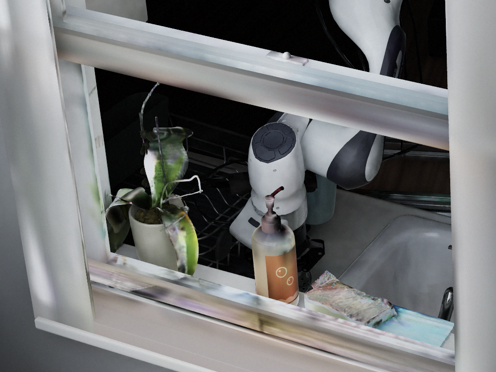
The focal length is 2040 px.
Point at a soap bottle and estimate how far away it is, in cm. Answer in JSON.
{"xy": [267, 266], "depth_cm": 287.4}
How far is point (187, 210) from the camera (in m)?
2.92
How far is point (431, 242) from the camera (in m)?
3.50
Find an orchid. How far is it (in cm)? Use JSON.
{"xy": [155, 216], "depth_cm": 297.5}
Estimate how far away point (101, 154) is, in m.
3.00
